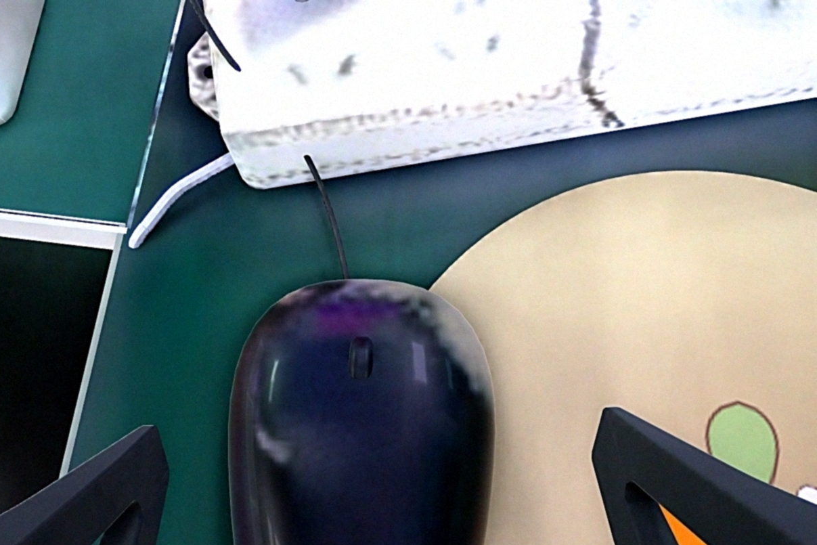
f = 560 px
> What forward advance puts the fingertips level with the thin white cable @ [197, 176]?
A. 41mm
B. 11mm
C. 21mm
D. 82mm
D. 82mm
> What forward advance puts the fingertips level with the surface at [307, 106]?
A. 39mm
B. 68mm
B. 68mm
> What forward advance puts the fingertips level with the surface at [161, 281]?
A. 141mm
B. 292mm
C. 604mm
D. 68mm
D. 68mm
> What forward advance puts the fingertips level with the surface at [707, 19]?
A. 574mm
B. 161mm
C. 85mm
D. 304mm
C. 85mm
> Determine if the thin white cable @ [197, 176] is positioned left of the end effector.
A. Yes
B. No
A. Yes
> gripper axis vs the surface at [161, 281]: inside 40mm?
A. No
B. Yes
A. No
